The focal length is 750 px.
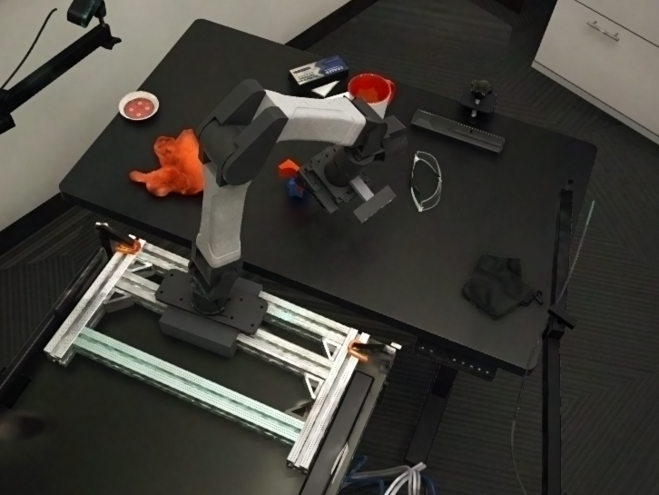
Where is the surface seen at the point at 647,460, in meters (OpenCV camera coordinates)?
(0.906, 0.605, 2.132)

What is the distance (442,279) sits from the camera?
4.689 ft

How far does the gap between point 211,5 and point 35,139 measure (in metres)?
0.707

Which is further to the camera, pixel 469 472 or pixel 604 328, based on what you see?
pixel 604 328

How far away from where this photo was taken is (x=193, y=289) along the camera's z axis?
1.296 m

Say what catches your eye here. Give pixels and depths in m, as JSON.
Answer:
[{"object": "black clamp", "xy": [477, 94], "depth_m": 1.605}, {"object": "black drawstring bag", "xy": [490, 283], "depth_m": 1.400}, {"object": "clear safety glasses", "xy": [432, 161], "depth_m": 1.577}, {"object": "orange cloth", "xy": [180, 158], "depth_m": 1.529}, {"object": "eraser box", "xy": [340, 72], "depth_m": 1.695}]

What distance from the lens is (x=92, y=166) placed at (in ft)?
5.072

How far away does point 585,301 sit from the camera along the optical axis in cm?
241.9

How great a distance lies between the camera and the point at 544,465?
1.050 m

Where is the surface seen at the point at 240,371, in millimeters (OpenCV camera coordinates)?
(-160, 223, 1338)

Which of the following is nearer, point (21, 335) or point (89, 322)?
point (89, 322)

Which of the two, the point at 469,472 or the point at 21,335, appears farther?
the point at 21,335

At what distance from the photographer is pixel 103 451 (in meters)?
1.244

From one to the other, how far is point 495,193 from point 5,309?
1.556 meters

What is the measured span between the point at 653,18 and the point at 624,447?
1.420m

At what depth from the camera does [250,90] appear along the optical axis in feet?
3.439

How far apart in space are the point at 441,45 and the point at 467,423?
5.290ft

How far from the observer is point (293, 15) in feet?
9.198
